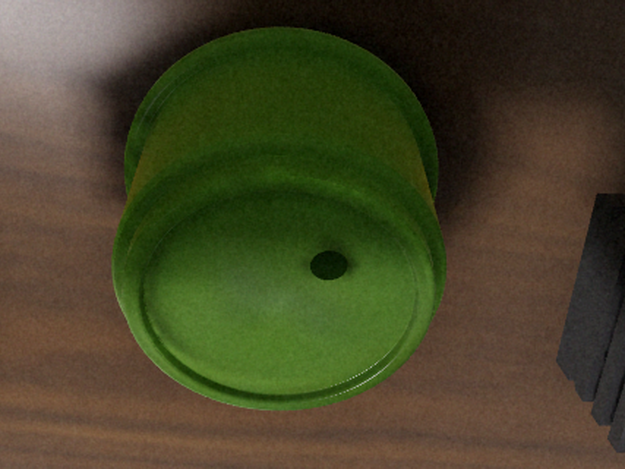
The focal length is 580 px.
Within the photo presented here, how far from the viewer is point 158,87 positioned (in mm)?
82

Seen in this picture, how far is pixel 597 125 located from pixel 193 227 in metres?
0.067

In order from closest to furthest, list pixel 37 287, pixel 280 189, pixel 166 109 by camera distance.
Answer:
pixel 280 189
pixel 166 109
pixel 37 287

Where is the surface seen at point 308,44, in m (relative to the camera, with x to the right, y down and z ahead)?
(-0.001, -0.026, 0.079)

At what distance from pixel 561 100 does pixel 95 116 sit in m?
0.071

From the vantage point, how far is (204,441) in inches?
5.29

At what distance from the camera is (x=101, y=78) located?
0.085 meters

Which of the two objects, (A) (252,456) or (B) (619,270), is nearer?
(B) (619,270)

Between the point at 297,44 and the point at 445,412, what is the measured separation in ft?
0.295

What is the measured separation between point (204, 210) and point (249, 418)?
0.081 meters

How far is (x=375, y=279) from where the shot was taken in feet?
0.224

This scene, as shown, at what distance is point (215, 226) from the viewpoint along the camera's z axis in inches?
2.49

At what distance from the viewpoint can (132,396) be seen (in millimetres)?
125

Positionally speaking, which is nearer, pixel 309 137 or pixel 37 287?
pixel 309 137

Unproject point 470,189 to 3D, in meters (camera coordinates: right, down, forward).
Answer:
(0.027, -0.008, 0.098)

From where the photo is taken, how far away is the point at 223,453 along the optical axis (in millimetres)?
137

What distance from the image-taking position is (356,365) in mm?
77
